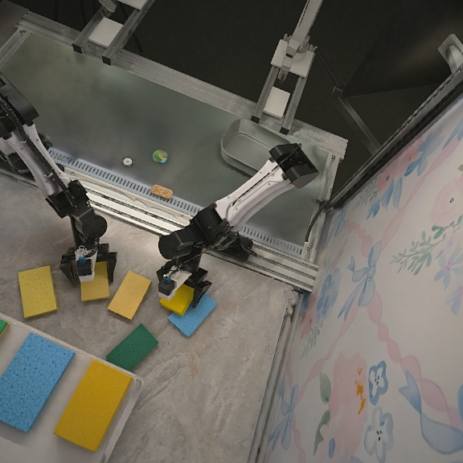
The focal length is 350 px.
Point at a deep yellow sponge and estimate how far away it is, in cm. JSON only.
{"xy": [97, 380], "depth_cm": 53.5}
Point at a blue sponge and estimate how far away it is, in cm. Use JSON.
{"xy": [28, 383], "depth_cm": 52.7}
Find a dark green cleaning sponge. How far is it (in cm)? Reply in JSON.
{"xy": [123, 358], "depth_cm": 87.6}
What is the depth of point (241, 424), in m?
0.887
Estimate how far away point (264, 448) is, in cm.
91.1
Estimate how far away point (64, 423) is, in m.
0.507
